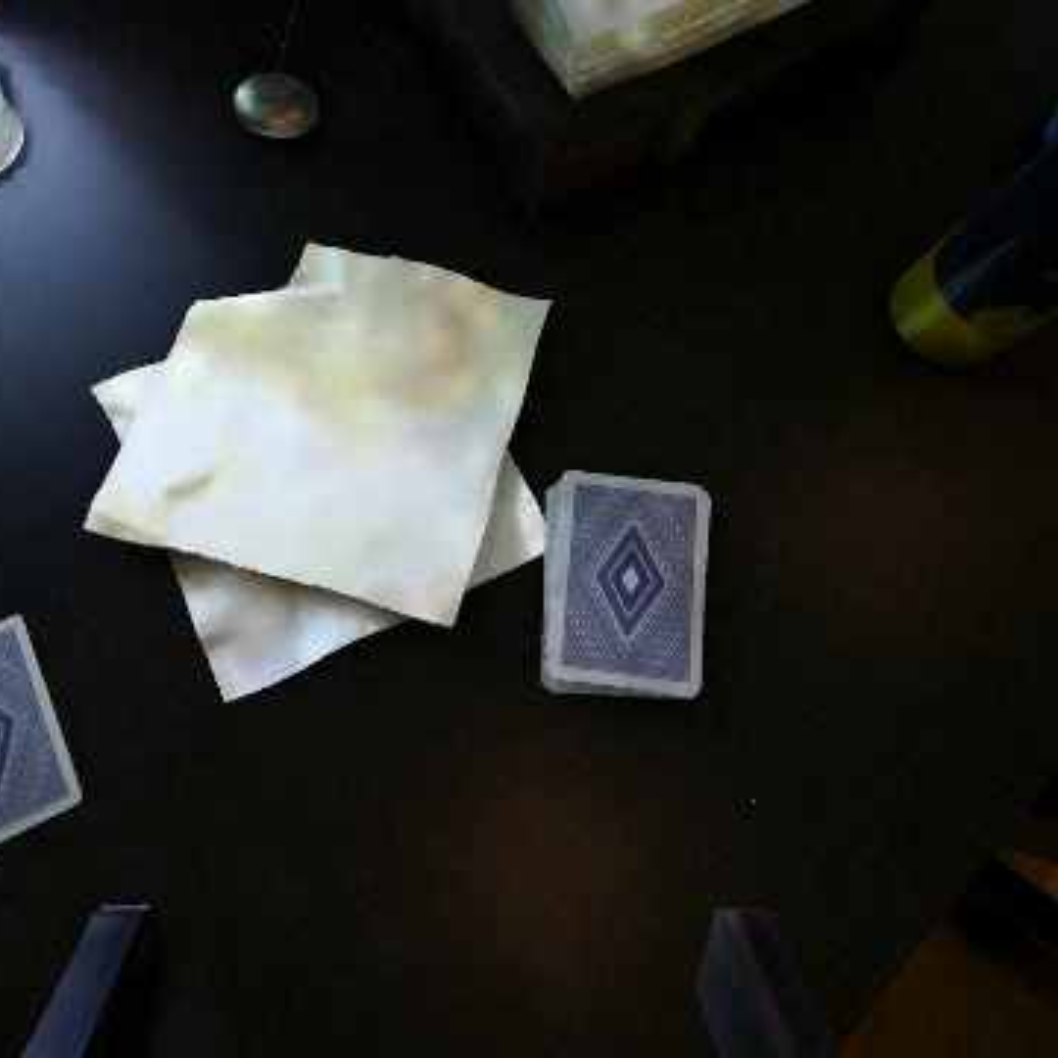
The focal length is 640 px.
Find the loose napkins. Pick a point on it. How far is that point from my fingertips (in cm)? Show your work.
Where the fingertips would meet: at (436, 869), depth ≈ 11.2 cm
Loose napkins: at (357, 392), depth ≈ 29.2 cm
Ahead = object depth - fingertip depth = 29.2 - 11.2 = 18.0 cm
Right of the fingertips ≈ -4.0 cm
Down from the fingertips ≈ -12.2 cm
Total distance = sqrt(ahead^2 + right^2 + down^2) = sqrt(18.0^2 + (-4.0)^2 + (-12.2)^2) = 22.1 cm
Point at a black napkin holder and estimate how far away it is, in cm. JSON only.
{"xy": [774, 72], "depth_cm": 30.8}
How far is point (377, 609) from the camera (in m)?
0.28
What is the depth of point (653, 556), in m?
0.27
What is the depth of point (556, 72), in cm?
29.8
